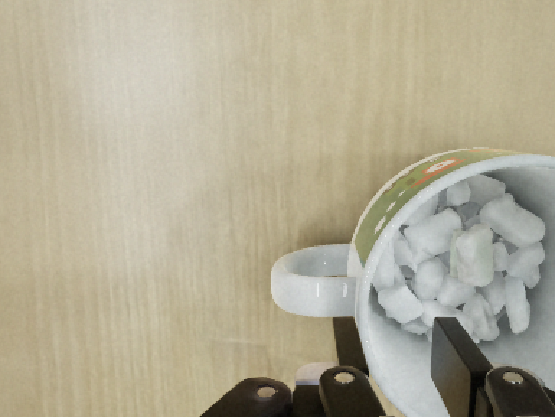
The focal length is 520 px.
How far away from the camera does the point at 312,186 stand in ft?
0.91

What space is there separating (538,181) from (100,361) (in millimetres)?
255

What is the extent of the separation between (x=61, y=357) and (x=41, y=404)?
34mm

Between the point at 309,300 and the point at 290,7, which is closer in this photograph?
the point at 309,300

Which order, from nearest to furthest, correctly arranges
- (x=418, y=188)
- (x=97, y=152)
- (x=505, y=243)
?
1. (x=418, y=188)
2. (x=505, y=243)
3. (x=97, y=152)

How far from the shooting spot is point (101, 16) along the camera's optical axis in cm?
26.5

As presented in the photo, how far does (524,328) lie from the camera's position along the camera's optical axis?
25.2 centimetres

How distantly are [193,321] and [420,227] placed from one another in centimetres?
13.6

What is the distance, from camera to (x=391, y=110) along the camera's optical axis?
0.884 ft

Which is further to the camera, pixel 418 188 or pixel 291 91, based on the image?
pixel 291 91

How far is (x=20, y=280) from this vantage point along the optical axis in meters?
0.29

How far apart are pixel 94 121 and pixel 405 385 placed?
202 millimetres

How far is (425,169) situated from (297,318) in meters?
0.12

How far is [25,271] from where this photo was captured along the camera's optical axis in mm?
293

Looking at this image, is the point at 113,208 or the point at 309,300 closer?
the point at 309,300

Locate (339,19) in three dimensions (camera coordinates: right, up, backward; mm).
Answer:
(31, 95, -262)

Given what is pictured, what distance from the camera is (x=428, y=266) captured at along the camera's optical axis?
0.844 feet

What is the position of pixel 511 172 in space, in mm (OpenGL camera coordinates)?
(114, 18, -250)

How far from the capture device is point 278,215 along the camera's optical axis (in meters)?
0.28

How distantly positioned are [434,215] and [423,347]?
0.234 ft

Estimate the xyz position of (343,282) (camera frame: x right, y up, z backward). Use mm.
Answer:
(27, -30, -207)

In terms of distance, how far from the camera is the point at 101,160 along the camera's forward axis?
0.917 ft

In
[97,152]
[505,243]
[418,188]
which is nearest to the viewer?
[418,188]
